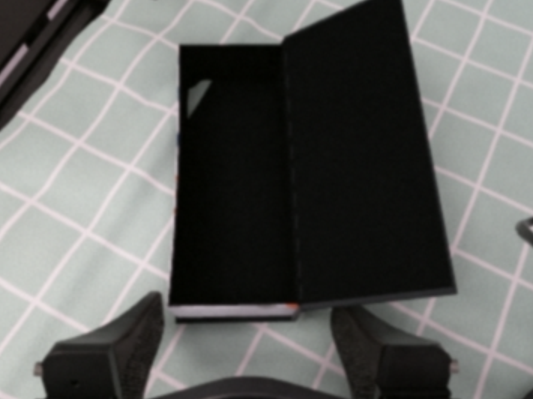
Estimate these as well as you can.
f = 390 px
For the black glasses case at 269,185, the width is 13.4cm.
